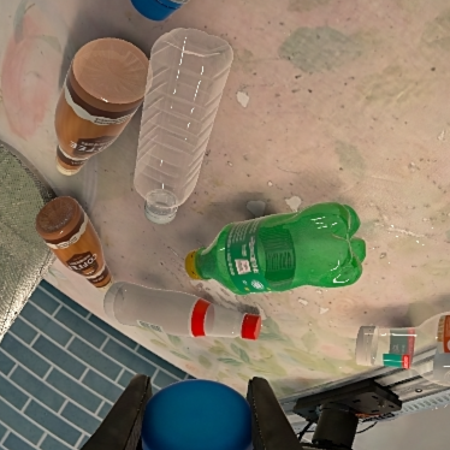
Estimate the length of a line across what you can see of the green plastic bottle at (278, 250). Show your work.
Actual size ≈ 5.9 cm
Opposite edges: (276, 214), (282, 290)
Size in the image = √((282 − 276)² + (290 − 214)²) = 76 px
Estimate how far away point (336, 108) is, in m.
0.211
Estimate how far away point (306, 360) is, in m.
0.455
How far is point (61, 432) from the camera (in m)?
0.587
